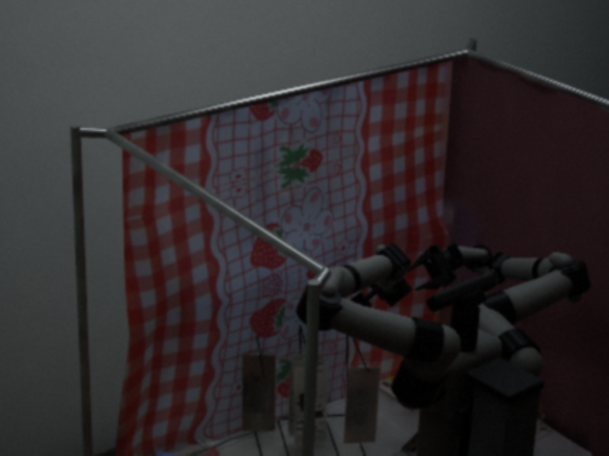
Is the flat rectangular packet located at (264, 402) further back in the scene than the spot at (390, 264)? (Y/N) Y
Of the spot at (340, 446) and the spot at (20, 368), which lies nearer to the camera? The spot at (340, 446)
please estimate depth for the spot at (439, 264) Approx. 3.55 m
